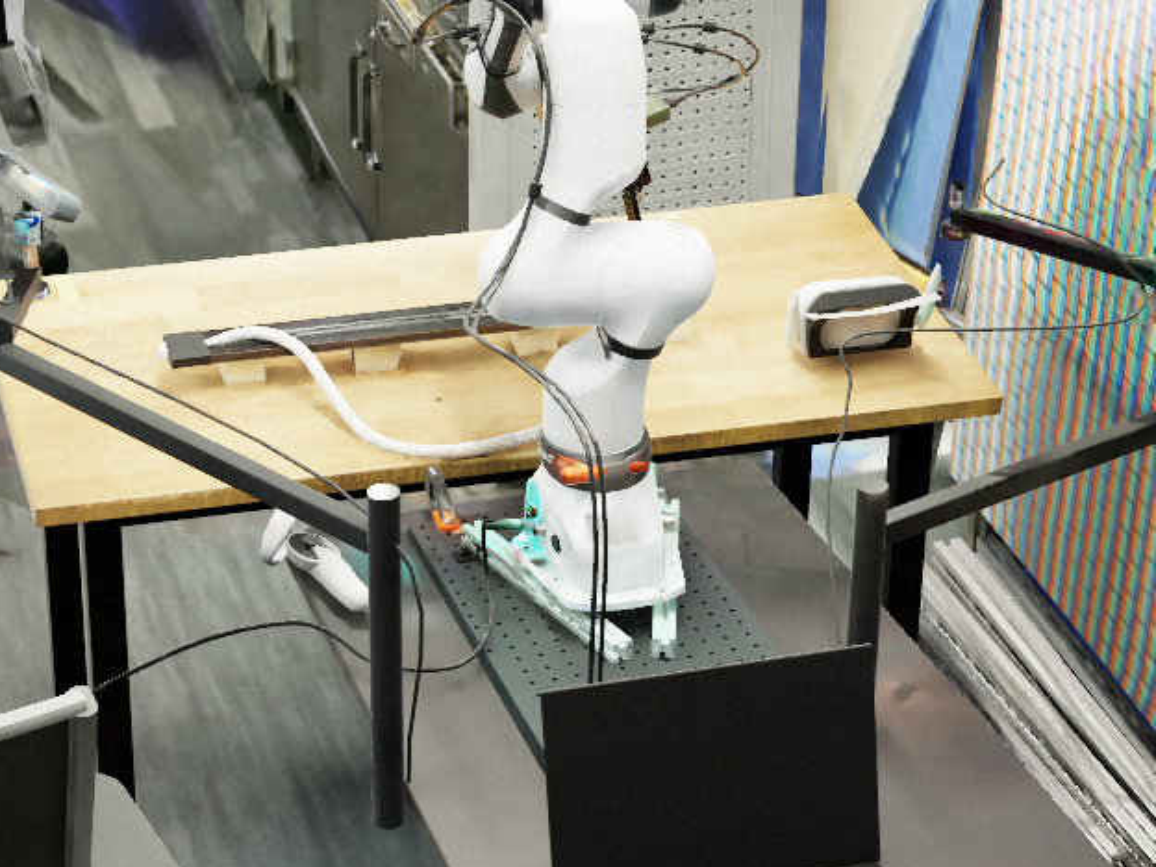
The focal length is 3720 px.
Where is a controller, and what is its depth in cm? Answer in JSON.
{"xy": [302, 552], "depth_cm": 421.1}
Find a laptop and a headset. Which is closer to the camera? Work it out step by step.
Laptop: at (740, 795), depth ≈ 367.7 cm
Headset: at (873, 308), depth ≈ 464.5 cm
Depths: 367.7 < 464.5
Answer: laptop
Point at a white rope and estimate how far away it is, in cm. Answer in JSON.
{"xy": [497, 445], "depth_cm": 447.6}
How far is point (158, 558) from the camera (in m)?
5.69
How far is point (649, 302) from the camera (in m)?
3.99
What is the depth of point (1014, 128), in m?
5.24
